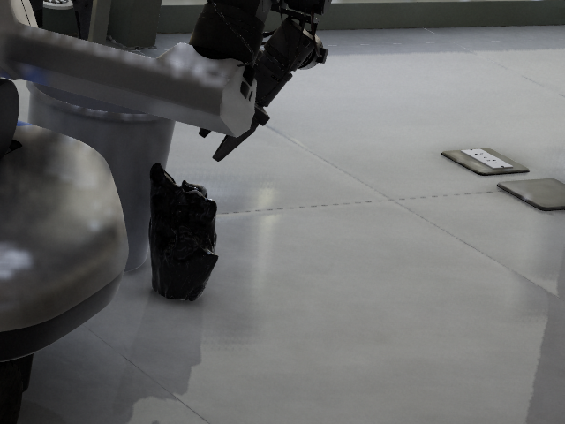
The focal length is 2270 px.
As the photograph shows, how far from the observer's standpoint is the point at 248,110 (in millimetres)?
2755

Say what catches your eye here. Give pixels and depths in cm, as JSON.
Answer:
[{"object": "black crumpled trash", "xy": [192, 253], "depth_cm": 312.8}]

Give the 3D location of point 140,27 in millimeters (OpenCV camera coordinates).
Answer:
(-272, -353, 4348)

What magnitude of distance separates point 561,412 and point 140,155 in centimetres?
68.1

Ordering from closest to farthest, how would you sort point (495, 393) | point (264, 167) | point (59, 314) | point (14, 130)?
point (59, 314), point (14, 130), point (495, 393), point (264, 167)

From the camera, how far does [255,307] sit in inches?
126.18

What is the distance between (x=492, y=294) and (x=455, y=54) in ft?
4.553

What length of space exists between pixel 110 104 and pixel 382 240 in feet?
1.680

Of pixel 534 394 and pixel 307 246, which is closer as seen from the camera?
pixel 534 394

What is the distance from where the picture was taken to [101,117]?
3.115 m

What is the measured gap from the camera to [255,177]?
3751 mm

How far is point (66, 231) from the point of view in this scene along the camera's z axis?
2.644m

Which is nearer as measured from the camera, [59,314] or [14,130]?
[59,314]

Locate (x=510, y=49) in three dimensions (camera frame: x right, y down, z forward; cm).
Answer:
(48.8, -34.6, 484.4)

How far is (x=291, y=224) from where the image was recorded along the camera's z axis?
356.0cm

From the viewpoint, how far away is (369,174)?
12.689 ft

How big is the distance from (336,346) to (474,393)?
0.206 meters

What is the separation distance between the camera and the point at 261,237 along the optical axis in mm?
3483
